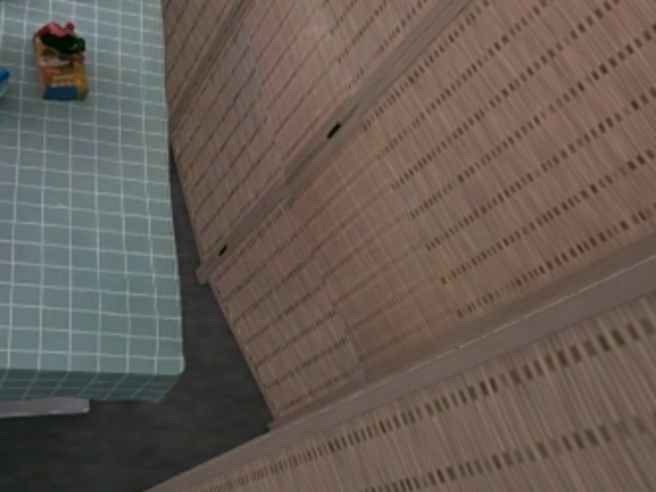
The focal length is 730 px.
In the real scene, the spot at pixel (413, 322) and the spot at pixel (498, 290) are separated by twenty-three centimetres, point to point.
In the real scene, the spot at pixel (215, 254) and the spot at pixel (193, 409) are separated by forty-three centimetres, point to point.
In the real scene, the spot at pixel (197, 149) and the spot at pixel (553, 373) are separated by one hundred sixty centimetres, point to point.
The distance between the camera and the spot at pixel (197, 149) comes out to two hundred twelve centimetres.
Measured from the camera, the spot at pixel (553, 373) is sixty-eight centimetres away.
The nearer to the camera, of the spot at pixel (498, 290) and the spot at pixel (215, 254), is the spot at pixel (498, 290).
